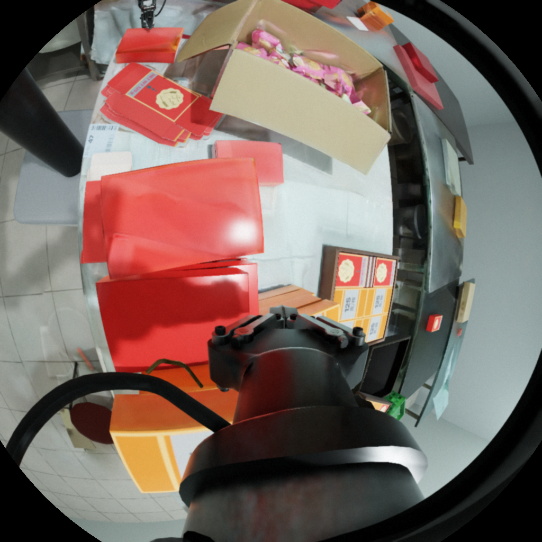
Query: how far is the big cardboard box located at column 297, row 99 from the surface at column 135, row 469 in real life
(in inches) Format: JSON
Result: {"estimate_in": 22.1}
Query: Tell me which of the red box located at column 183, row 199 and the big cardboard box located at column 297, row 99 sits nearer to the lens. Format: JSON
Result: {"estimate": "red box"}
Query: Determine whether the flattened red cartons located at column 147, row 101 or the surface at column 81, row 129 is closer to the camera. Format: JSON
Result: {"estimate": "flattened red cartons located at column 147, row 101"}
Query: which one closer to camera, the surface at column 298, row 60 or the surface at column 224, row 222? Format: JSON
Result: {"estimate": "surface at column 224, row 222"}
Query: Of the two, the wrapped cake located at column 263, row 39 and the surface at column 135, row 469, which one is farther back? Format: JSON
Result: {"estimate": "wrapped cake located at column 263, row 39"}
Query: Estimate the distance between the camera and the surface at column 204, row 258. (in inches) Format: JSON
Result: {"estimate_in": 7.8}
